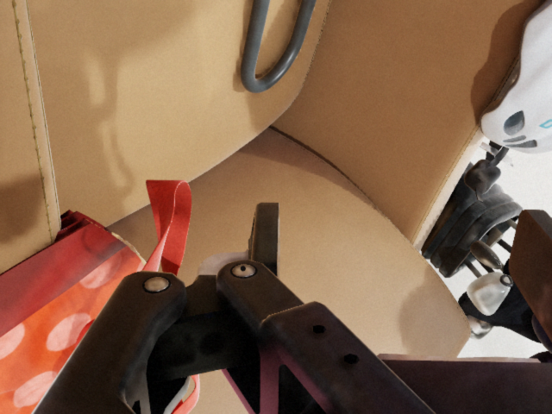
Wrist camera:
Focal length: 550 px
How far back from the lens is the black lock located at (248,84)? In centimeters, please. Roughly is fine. 64 cm
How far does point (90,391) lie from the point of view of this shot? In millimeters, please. 86 mm
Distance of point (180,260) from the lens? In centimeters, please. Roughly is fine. 30 cm
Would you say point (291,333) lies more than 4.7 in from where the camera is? no
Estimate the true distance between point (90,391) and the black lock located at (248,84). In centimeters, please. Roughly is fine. 58 cm
